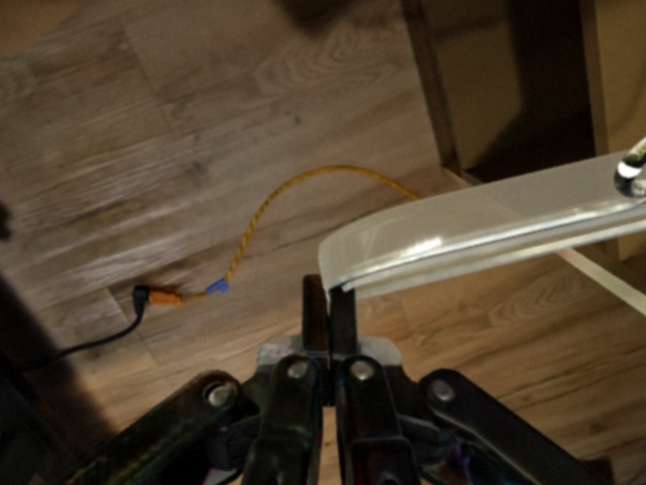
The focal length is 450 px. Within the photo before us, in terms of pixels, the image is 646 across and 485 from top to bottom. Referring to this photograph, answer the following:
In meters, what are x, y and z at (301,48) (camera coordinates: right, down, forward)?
(-0.031, -0.279, 0.655)

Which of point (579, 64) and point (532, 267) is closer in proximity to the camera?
point (579, 64)

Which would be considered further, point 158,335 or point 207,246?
point 158,335

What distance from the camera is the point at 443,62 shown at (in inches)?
22.21

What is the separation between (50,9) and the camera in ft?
1.580

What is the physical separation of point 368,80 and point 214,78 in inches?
8.88

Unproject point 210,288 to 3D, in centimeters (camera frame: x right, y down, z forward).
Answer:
(-19.0, 7.9, 76.9)

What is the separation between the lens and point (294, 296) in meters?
0.797

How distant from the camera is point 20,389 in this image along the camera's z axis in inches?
28.12

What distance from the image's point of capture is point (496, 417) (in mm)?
96

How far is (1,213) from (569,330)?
1.012 meters

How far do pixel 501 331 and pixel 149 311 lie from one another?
25.56 inches

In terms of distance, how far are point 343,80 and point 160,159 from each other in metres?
0.301

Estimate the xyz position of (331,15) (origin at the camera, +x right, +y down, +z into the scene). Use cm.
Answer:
(1.2, -32.0, 64.4)

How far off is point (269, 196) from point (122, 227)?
24.1 centimetres

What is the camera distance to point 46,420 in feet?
2.425

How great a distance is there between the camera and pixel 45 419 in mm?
738

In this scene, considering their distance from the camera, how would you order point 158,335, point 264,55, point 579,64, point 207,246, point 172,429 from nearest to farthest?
point 172,429
point 579,64
point 264,55
point 207,246
point 158,335

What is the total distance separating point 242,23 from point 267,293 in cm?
42.4

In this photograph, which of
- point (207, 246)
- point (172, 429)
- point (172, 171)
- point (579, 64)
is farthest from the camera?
point (207, 246)

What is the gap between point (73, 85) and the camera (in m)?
0.650

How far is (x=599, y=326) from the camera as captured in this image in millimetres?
874
